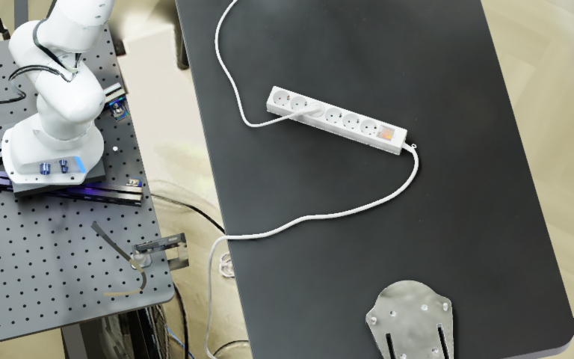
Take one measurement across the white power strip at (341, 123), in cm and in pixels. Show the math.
Actual size ≈ 5.8 cm
Opposite edges: (338, 134), (346, 109)
Size in the image = √((346 − 338)² + (134 − 109)²) = 26 px
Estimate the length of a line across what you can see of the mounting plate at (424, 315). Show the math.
Actual size ≈ 18.8 cm
Opposite edges: (365, 319), (452, 319)
Size in the image = 452 − 365 = 87 px
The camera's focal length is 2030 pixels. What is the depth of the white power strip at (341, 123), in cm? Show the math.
Distance = focal length × actual size / size in the image = 2030 × 5.8 / 26 = 452.8 cm
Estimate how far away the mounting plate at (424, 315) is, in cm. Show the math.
Distance = focal length × actual size / size in the image = 2030 × 18.8 / 87 = 438.7 cm
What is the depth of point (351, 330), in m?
4.387
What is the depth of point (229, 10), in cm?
472.9
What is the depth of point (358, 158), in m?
4.566
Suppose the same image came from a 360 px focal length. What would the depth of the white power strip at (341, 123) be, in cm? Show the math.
Distance = focal length × actual size / size in the image = 360 × 5.8 / 26 = 80.3 cm
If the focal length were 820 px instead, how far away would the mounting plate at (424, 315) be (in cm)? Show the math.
Distance = focal length × actual size / size in the image = 820 × 18.8 / 87 = 177.2 cm
